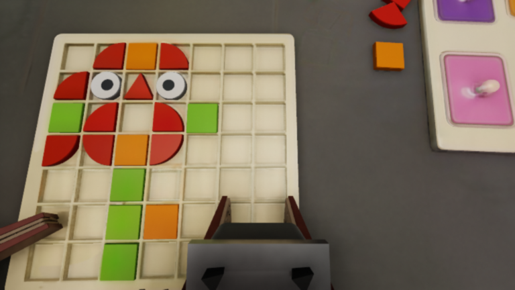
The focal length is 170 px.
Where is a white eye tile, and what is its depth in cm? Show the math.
Location: (165, 89)
Opposite edges: (156, 85), (187, 85)
Size in pixels = 187 − 156 = 31 px
Actual size ≈ 2.7 cm
Depth = focal length × actual size ÷ size in pixels = 170 × 2.7 ÷ 31 = 14.8 cm
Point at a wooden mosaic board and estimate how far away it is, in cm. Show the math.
Location: (263, 115)
Opposite edges: (30, 161), (297, 161)
Size in pixels = 297 − 30 = 267 px
Actual size ≈ 22.2 cm
Depth = focal length × actual size ÷ size in pixels = 170 × 22.2 ÷ 267 = 14.1 cm
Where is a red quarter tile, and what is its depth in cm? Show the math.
Location: (66, 148)
Opposite edges: (61, 135), (61, 163)
Size in pixels = 163 − 135 = 28 px
Actual size ≈ 2.3 cm
Depth = focal length × actual size ÷ size in pixels = 170 × 2.3 ÷ 28 = 14.0 cm
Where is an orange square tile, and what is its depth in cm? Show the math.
Location: (385, 59)
Opposite edges: (388, 42), (388, 70)
Size in pixels = 70 − 42 = 28 px
Actual size ≈ 2.7 cm
Depth = focal length × actual size ÷ size in pixels = 170 × 2.7 ÷ 28 = 16.4 cm
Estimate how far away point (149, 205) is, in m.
0.14
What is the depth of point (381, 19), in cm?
16.8
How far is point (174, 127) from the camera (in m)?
0.15
